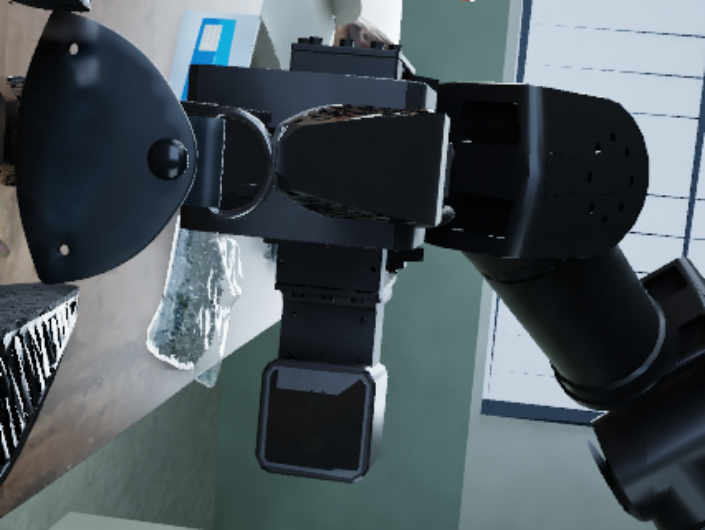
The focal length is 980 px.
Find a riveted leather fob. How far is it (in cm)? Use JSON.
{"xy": [93, 171], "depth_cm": 19.0}
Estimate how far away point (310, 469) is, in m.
0.387
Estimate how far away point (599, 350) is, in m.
0.578
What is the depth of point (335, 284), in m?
0.382
